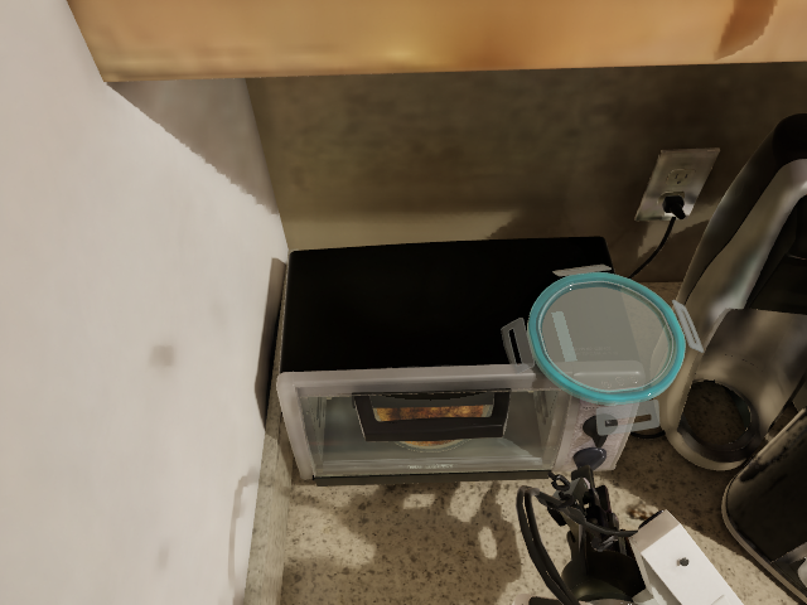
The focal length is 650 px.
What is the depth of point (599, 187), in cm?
85.7
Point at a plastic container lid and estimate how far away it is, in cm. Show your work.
Position in the image: (613, 356)
Opposite edges: (539, 295), (666, 388)
Apparent span = √((666 - 539)² + (388 - 295)²) = 157 px
Actual span ≈ 16.2 cm
Depth = focal length · actual span / apparent span = 650 · 16.2 / 157 = 67.1 cm
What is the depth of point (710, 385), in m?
0.909
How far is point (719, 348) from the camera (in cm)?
81.5
